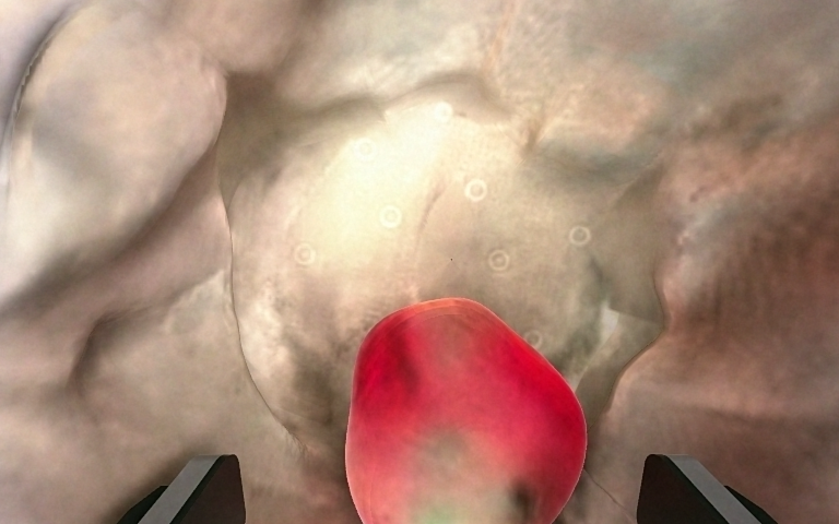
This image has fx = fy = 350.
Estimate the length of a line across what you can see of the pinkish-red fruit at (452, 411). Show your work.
True span: about 6.8 cm
Opposite edges: (349, 411), (582, 411)
Span in the image = 582 - 349 = 233 px
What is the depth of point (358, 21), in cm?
9.6
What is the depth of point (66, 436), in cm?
6.8
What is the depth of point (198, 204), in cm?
9.0
